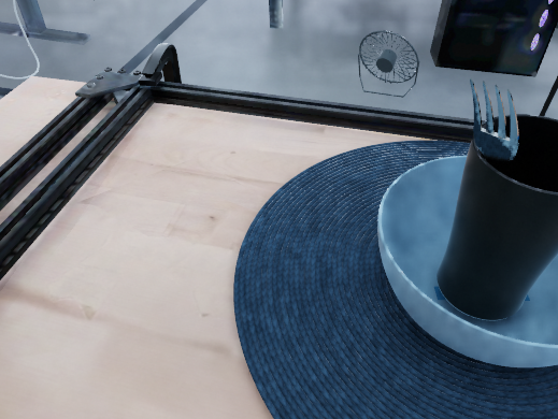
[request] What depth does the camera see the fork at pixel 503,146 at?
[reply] Around 9.8 in.
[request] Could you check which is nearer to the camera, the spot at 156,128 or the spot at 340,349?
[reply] That would be the spot at 340,349.
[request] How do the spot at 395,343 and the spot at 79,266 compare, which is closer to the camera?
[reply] The spot at 395,343.
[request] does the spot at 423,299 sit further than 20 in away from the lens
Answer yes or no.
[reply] No
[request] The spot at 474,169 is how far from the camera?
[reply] Maybe 10.7 in.
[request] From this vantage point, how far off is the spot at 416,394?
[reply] About 11.9 in from the camera.
